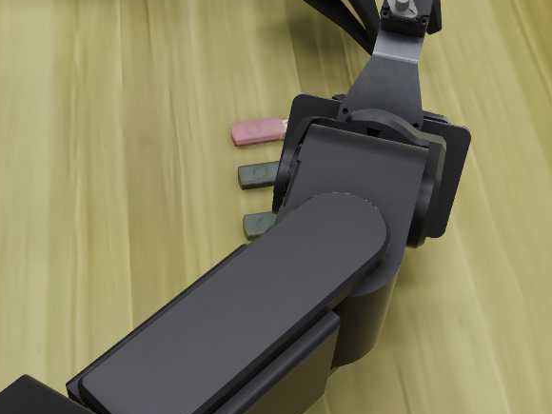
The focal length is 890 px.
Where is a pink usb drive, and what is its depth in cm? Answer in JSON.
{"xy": [256, 134], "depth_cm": 65.3}
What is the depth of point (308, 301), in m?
0.354
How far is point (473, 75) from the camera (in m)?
0.681
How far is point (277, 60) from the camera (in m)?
0.703
